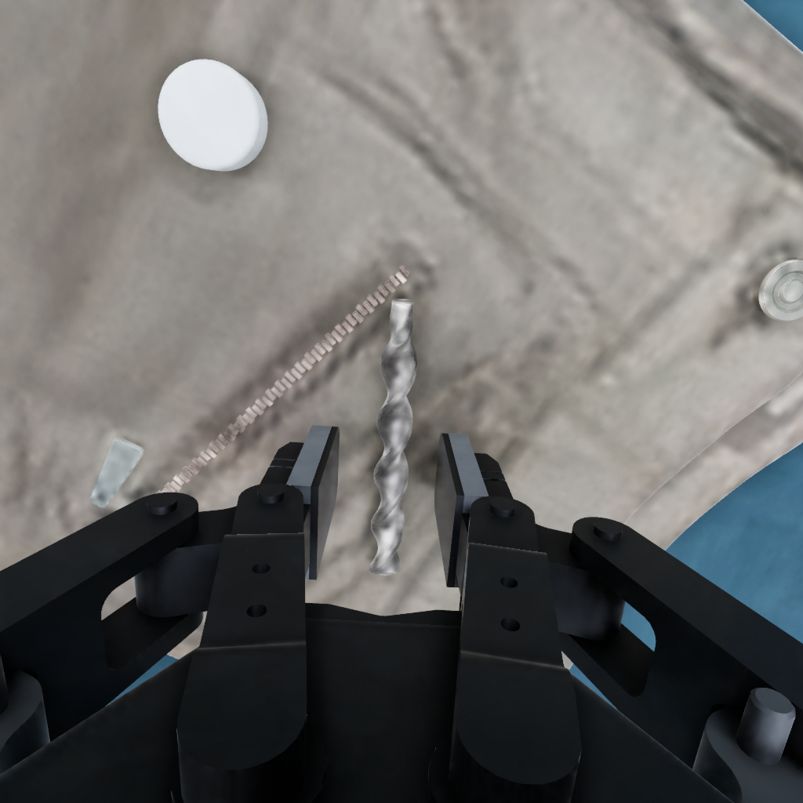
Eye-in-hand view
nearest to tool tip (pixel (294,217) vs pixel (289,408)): pixel (289,408)
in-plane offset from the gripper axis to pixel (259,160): left: 0.029 m / up: 0.075 m
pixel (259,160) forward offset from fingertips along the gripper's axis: 0.009 m
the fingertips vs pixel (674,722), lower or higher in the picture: higher
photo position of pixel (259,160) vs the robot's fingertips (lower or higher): higher
